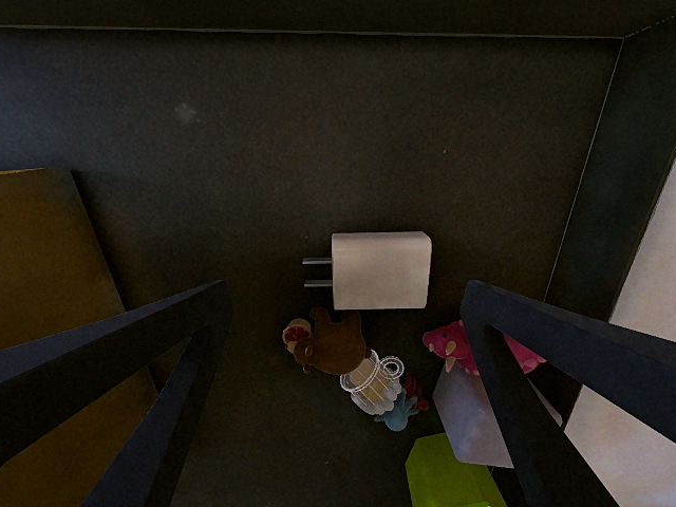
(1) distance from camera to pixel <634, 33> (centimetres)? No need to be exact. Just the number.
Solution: 10
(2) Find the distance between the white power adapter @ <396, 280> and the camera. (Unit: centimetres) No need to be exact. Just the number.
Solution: 12
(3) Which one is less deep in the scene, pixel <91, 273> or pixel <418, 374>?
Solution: pixel <91, 273>
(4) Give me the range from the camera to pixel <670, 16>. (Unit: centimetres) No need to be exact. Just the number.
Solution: 9
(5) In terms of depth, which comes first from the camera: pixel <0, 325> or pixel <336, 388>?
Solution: pixel <0, 325>
